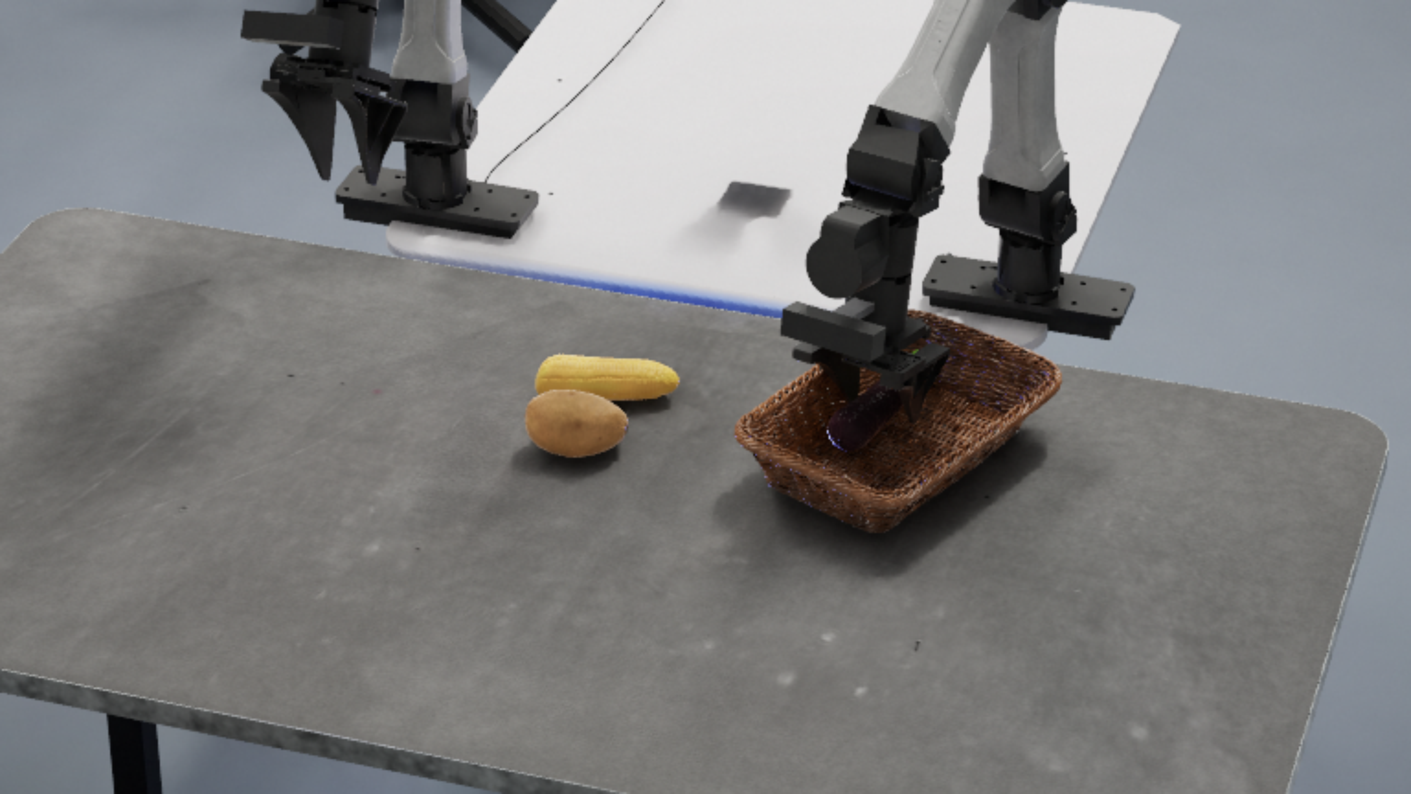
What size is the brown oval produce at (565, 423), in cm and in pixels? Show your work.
Actual size: about 9.3 cm
Edge pixels: (525, 423), (627, 423)
Size in pixels = 627 - 525 = 102 px
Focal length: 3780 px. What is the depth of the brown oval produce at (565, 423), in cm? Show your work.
Distance = focal length * actual size / size in pixels = 3780 * 9.3 / 102 = 344.6 cm
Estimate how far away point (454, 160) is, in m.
3.790
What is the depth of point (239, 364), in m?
3.597
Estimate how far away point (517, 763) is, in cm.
306.4
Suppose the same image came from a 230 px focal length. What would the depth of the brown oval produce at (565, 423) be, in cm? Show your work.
Distance = focal length * actual size / size in pixels = 230 * 9.3 / 102 = 21.0 cm
